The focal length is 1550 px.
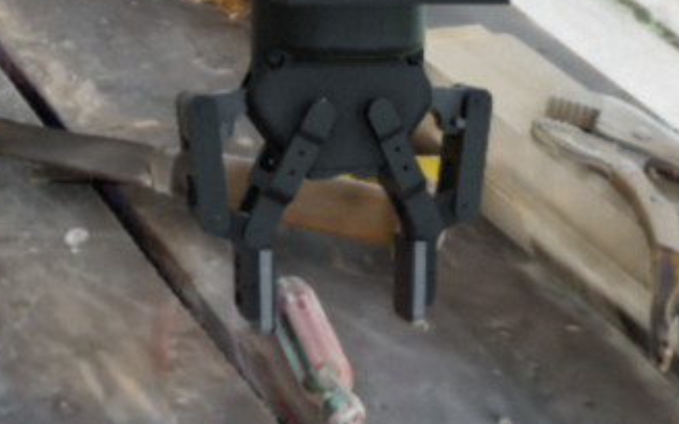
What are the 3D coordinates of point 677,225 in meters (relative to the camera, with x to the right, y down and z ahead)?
(0.165, 0.006, 0.746)

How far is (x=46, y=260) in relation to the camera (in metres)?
0.754

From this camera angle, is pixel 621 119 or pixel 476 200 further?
pixel 621 119

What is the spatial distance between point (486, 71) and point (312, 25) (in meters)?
0.270

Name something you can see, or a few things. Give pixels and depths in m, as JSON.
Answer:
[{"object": "wood handled chisel", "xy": [46, 150], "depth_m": 0.804}, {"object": "red handled screwdriver", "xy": [335, 400], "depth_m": 0.658}]

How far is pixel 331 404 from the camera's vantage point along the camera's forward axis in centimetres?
65.7

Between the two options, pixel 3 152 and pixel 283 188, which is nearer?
pixel 283 188

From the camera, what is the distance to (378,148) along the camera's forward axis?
0.667 m

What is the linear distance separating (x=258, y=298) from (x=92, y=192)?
0.582 feet

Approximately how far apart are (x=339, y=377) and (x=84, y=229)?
0.180 m

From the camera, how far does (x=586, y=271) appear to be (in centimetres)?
77.5

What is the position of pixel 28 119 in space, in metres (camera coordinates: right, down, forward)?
(-0.171, -0.051, 0.863)

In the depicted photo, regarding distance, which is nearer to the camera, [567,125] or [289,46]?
[289,46]

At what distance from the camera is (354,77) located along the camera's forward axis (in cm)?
66.0

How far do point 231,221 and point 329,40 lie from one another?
0.089 meters

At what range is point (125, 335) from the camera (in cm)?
71.3

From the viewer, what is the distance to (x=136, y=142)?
0.817 meters

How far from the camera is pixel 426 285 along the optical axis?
69.2 centimetres
